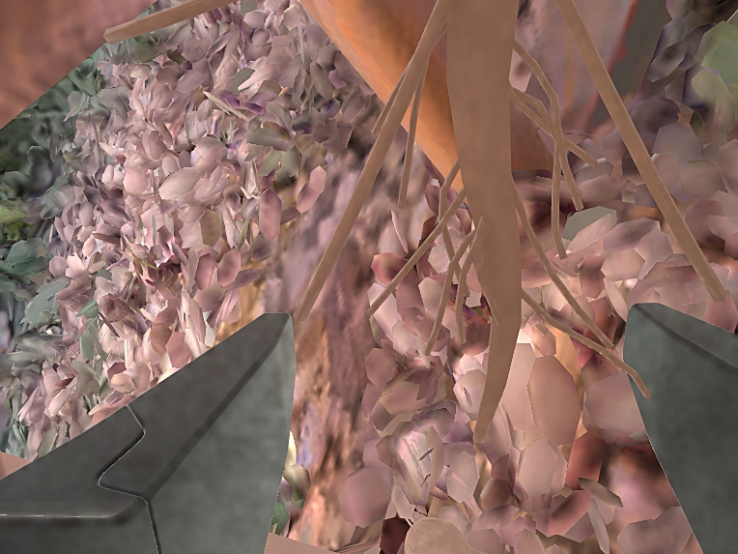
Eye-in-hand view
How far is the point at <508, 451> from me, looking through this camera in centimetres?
17.5 centimeters.
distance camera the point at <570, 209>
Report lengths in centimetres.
19.1 centimeters.
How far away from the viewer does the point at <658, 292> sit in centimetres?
15.6 centimeters.
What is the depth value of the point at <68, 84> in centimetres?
59.1 centimeters.
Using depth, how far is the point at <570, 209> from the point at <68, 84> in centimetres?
52.8 centimeters.
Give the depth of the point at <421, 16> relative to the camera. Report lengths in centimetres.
15.8 centimeters.
